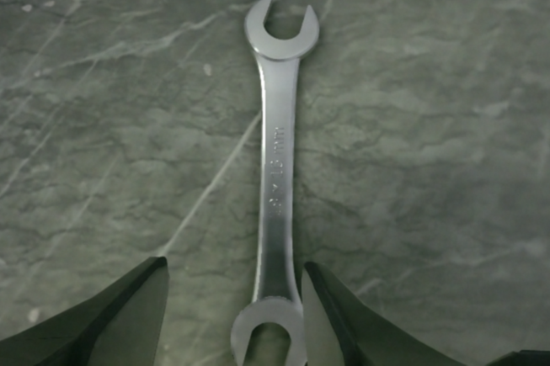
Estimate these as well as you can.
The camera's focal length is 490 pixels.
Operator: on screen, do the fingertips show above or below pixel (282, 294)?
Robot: The fingertips appear above pixel (282, 294) in the 2D image.
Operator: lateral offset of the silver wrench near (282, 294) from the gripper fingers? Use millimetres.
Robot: It's 14 millimetres right.
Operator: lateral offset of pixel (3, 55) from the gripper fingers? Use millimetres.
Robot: It's 118 millimetres left.
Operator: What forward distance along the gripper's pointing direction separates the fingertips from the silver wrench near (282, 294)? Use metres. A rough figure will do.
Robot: Close to 0.02 metres.
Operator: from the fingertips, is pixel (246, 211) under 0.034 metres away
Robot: No
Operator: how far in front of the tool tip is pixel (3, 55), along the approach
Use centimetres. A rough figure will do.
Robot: Looks like 12 centimetres.
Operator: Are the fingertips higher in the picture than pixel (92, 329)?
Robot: Yes.
